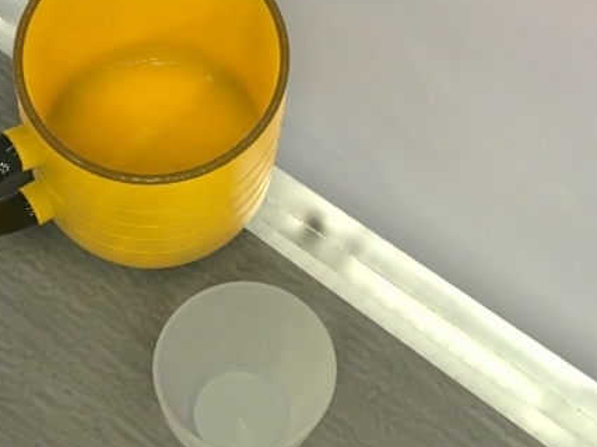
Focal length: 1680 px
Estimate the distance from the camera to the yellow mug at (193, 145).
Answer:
60.8 centimeters
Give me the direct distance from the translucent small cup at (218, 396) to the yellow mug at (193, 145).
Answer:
9.4 centimeters
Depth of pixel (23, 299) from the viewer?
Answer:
58.8 centimeters
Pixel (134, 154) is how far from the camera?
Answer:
60.5 centimeters
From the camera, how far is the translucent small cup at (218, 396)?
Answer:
57.0 centimeters
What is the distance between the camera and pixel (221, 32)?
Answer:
59.1 centimeters
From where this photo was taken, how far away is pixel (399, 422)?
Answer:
58.1 centimeters
